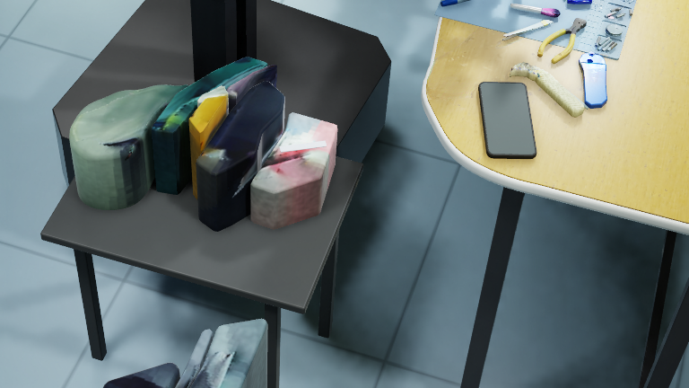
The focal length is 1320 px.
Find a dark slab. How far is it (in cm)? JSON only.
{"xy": [231, 199], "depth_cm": 234.8}
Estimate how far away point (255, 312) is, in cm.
286.6
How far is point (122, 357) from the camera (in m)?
2.774
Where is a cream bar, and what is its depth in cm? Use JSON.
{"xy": [562, 96], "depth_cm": 209.7}
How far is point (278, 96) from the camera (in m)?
2.399
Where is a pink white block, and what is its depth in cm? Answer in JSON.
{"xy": [283, 198], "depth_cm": 234.5}
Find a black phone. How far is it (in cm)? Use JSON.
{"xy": [509, 141], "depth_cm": 203.7}
